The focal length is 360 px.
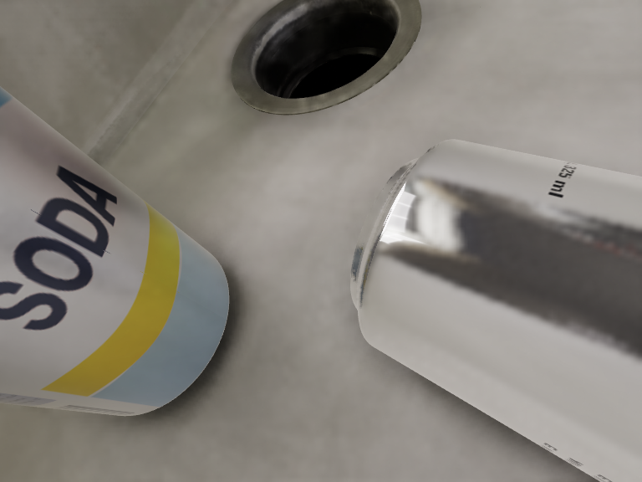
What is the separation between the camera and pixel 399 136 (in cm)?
15.3

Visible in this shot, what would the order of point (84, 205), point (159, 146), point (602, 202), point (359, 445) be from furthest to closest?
point (159, 146)
point (359, 445)
point (84, 205)
point (602, 202)

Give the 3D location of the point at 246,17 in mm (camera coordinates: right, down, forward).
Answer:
(-50, -150, 241)

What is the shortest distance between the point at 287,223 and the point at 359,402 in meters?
0.07

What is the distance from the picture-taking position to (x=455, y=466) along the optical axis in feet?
0.31

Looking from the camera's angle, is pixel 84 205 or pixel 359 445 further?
pixel 359 445

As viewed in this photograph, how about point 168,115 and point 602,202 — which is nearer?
point 602,202

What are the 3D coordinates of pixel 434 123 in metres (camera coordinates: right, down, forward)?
(0.048, -0.049, 0.150)

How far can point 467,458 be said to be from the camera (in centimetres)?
9.3

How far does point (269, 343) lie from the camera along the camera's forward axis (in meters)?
0.13

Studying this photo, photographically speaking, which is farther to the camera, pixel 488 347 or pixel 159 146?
pixel 159 146

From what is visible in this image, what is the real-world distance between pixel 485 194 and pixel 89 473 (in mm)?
155

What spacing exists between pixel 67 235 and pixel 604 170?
10.7 cm

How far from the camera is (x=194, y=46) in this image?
0.24m

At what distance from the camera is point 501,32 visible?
160mm

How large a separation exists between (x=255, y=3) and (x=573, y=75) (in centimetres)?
20.3

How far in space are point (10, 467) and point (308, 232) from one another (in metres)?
0.14

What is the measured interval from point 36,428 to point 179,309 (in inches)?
3.81

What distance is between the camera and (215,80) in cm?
22.0

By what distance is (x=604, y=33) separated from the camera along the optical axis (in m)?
0.14

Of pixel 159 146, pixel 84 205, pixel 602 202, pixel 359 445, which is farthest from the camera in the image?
pixel 159 146

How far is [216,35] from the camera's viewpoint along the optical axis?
0.24 meters

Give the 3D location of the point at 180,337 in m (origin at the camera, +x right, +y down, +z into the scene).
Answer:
(-0.042, 0.029, 0.106)
